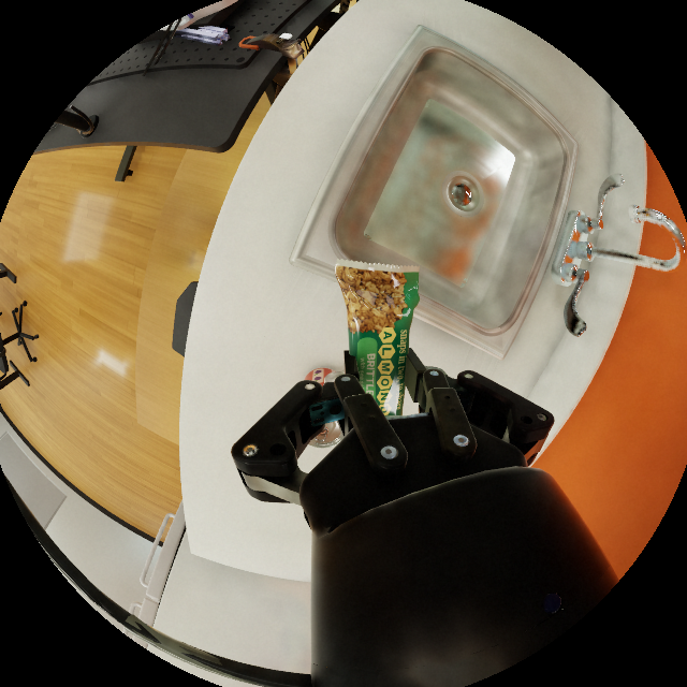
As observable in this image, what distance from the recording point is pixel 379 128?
0.233 m

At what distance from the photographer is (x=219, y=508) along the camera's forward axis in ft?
1.565

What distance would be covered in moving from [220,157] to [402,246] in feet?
3.669

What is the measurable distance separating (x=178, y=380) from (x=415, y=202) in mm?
1525

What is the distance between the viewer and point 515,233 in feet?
1.188

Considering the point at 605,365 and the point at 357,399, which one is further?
the point at 605,365

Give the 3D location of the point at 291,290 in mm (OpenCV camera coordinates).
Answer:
(-66, -67, 307)

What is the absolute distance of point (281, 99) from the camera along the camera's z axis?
20.9 cm

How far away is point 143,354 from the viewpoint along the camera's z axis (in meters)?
1.213

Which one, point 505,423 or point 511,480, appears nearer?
point 511,480

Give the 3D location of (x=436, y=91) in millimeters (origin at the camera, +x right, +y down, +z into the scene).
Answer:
(174, -471, 276)

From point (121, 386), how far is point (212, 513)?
4.870 ft

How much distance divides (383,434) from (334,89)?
38.5 centimetres

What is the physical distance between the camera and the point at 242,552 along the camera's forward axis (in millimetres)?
589

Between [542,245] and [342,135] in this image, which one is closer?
[342,135]

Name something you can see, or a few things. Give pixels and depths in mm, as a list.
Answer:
- green candy bar (373, 289): 152 mm
- faucet handle (576, 331): 243 mm
- faucet spout (605, 253): 210 mm

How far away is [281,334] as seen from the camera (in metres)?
0.327

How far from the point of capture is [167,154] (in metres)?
0.818
